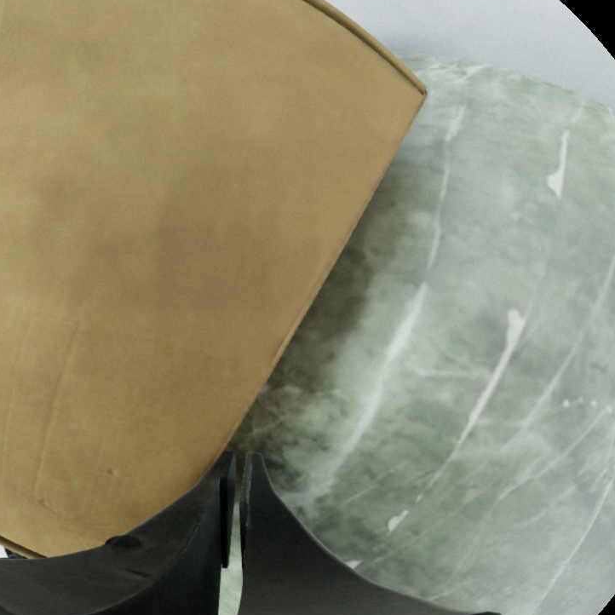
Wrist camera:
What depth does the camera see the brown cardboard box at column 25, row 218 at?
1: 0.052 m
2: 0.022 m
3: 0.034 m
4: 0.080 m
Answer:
1
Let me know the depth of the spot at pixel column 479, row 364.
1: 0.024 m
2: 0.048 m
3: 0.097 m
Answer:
3
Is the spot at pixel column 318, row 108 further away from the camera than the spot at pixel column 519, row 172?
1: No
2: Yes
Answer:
1
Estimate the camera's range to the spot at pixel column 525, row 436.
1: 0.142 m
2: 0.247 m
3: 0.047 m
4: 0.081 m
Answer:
4
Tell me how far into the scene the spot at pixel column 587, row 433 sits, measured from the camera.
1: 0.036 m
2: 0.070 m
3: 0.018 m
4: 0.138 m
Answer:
2
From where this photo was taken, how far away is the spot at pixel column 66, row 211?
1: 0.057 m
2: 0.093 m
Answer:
1
